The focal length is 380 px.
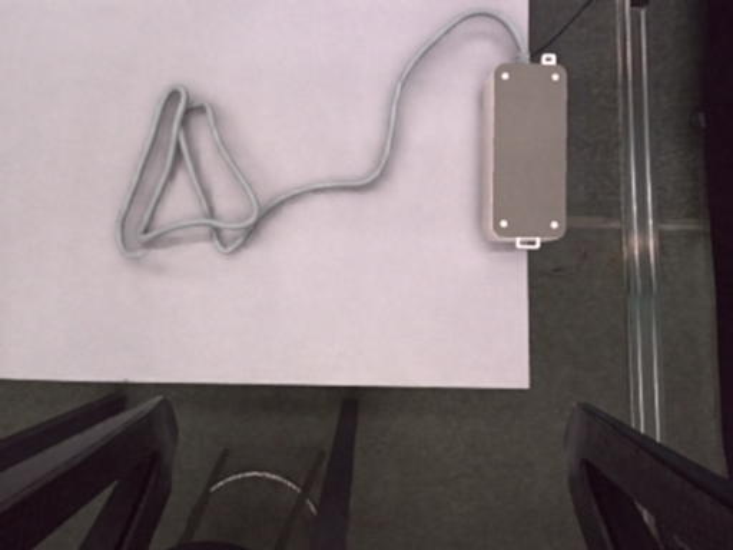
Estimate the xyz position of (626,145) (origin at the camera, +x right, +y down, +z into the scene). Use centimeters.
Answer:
(68.8, -34.3, 101.0)

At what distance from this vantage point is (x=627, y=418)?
1.008m

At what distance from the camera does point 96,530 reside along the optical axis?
0.077m

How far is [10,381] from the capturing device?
1.020m

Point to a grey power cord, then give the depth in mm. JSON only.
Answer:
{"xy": [139, 169], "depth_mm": 369}

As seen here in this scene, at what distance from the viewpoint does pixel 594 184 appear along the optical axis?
1.028m

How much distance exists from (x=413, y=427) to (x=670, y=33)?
4.179 feet

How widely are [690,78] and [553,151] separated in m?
1.063

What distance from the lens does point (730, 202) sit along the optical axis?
935 millimetres

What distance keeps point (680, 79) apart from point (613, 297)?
62.0 cm

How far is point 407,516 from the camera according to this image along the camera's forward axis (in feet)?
3.292

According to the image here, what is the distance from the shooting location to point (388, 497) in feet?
3.298

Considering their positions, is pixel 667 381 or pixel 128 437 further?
pixel 667 381

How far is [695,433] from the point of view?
1.006 metres

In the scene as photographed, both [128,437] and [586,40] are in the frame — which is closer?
[128,437]

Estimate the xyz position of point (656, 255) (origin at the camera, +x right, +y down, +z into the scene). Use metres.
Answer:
(0.760, -0.051, 1.001)

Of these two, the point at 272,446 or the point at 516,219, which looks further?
the point at 272,446

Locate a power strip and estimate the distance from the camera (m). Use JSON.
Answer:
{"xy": [533, 215], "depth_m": 0.356}

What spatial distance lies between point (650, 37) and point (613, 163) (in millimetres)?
362
